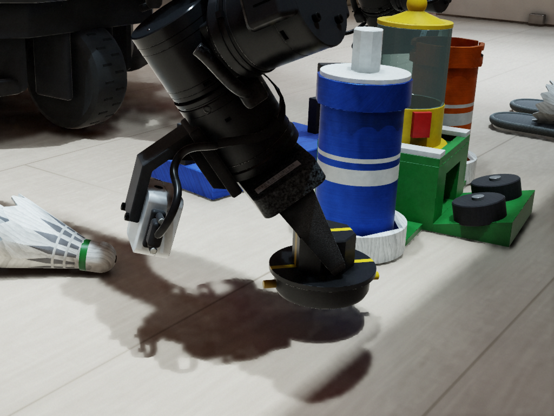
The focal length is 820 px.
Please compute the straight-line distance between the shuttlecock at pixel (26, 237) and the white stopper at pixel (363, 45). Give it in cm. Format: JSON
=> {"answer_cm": 31.6}
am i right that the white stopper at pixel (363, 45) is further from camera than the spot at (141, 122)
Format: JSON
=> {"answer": false}
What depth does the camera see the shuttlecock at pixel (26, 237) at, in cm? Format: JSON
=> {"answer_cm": 65.6}
